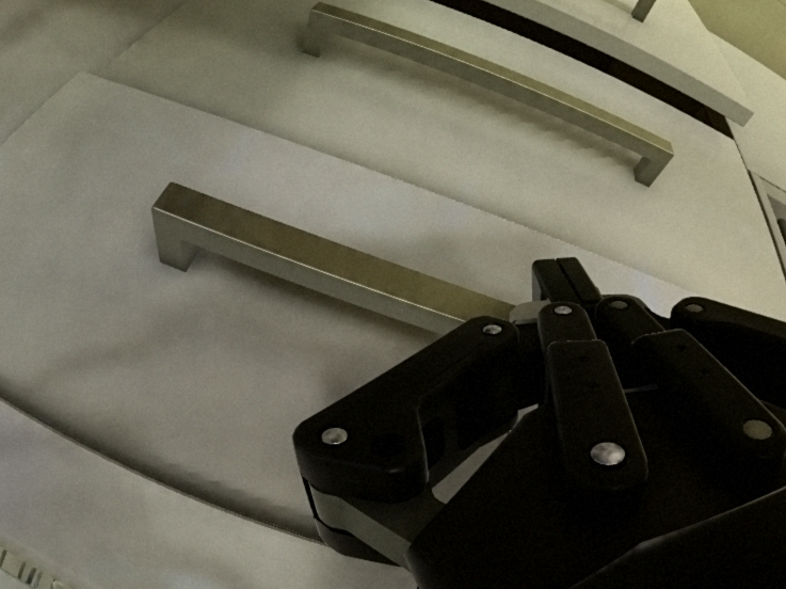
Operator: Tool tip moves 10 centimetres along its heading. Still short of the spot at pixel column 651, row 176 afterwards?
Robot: yes
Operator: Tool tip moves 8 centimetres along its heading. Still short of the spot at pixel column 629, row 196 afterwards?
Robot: yes
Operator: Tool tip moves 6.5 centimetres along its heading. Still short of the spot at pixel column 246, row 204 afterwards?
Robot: no
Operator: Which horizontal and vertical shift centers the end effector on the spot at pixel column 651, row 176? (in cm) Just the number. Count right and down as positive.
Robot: [+10.0, -0.8]
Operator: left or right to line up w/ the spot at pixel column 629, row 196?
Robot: right
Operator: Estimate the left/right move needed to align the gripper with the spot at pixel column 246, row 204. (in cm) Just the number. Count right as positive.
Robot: -11.5
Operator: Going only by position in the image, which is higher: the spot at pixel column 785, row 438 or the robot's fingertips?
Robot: the robot's fingertips
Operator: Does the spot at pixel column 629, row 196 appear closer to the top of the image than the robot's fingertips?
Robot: yes
